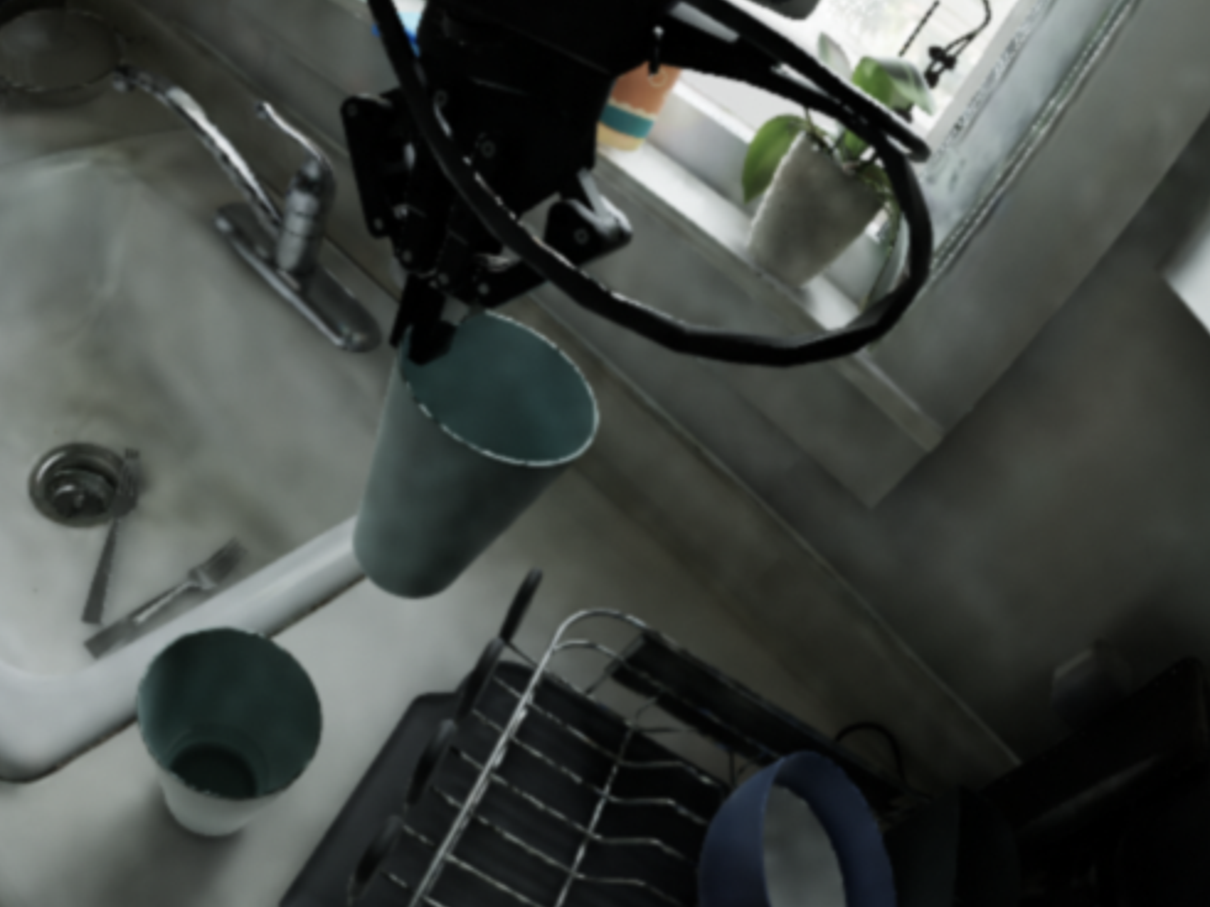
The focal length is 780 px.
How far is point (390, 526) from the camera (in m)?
0.34
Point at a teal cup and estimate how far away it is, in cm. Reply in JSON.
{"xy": [462, 447], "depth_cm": 28.4}
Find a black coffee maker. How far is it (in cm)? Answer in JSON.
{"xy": [1191, 883], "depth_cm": 29.7}
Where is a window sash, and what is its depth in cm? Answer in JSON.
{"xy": [1068, 25], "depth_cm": 42.8}
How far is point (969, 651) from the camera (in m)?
0.60
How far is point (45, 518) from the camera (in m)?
0.68
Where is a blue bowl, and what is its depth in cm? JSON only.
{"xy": [868, 893], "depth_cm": 43.4}
